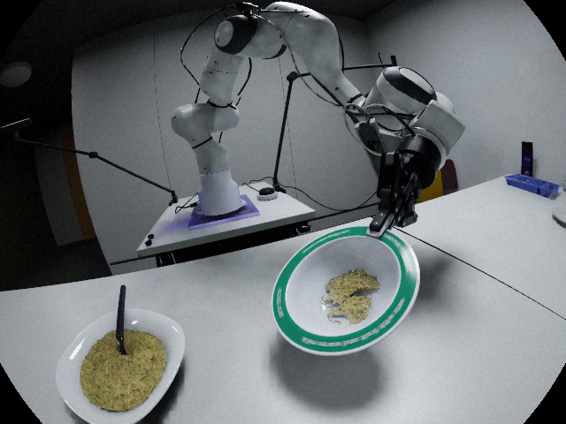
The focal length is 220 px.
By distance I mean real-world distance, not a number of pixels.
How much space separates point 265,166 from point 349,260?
6.189ft

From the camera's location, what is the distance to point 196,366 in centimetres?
22.9

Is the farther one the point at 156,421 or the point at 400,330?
the point at 400,330

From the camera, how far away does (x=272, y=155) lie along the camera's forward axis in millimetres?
2064

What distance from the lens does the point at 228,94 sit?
0.607m

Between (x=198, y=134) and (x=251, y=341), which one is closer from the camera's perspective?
(x=251, y=341)

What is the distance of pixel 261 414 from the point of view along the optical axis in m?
0.163

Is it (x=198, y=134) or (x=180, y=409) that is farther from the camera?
(x=198, y=134)

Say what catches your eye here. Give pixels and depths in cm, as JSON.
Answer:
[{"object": "blue organizer tray", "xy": [518, 184], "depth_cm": 68.1}, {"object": "spoon", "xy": [123, 288], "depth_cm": 30.9}, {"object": "white bowl", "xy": [297, 282], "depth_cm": 26.0}, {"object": "white dish", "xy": [106, 323], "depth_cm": 25.2}]

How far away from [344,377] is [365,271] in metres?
0.134

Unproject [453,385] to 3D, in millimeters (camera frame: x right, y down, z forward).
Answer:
(190, 194, 138)

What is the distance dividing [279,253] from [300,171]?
1.755 metres

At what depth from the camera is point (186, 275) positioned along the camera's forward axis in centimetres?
46.1

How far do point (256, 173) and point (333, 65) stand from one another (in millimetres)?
1703

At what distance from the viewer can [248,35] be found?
38.1cm

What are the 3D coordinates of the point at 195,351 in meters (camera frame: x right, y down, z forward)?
(-0.126, 0.199, 0.255)

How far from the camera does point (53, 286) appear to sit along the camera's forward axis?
393 millimetres

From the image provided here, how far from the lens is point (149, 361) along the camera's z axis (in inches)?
8.10
